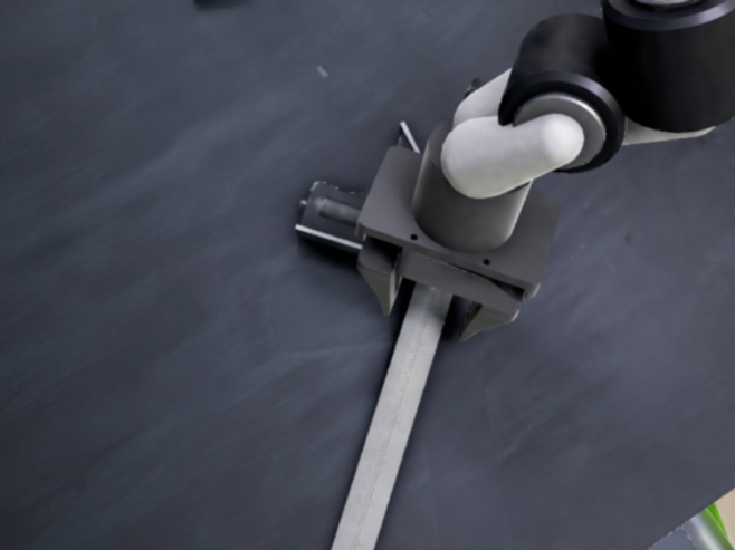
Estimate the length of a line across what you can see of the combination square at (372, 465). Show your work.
True size ≈ 2.5 cm
Edges: (358, 461), (397, 473)
Apparent size = √((397 − 358)² + (473 − 461)²) = 41 px
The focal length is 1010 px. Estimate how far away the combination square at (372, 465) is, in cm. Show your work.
Depth = focal length × true size ÷ apparent size = 1010 × 2.5 ÷ 41 = 61.6 cm
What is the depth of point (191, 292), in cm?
63.2
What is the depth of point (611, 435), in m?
0.636
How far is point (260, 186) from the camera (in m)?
0.648
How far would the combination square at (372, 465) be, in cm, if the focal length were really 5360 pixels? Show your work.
Depth = focal length × true size ÷ apparent size = 5360 × 2.5 ÷ 41 = 326.8 cm
